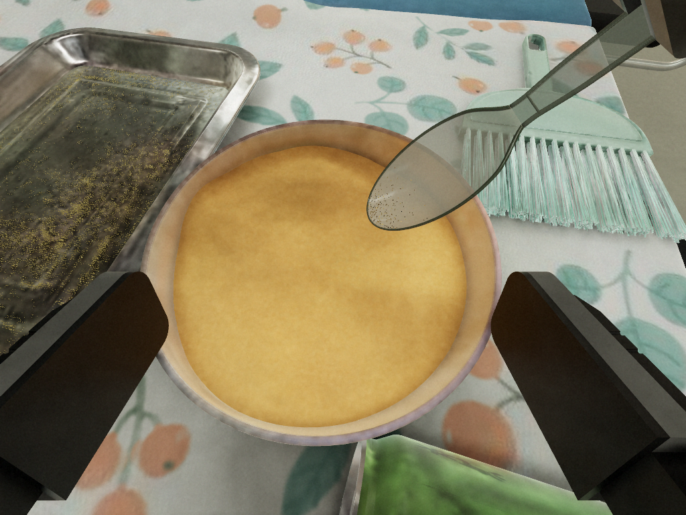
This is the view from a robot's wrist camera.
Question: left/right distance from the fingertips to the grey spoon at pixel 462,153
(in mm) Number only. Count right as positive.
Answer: 40

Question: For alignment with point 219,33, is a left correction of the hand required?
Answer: yep

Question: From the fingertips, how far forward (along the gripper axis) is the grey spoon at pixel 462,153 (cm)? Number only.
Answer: 3.1

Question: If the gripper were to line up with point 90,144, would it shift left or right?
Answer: left

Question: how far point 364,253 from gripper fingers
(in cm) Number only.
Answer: 4.2

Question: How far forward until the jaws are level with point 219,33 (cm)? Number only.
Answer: 26.8

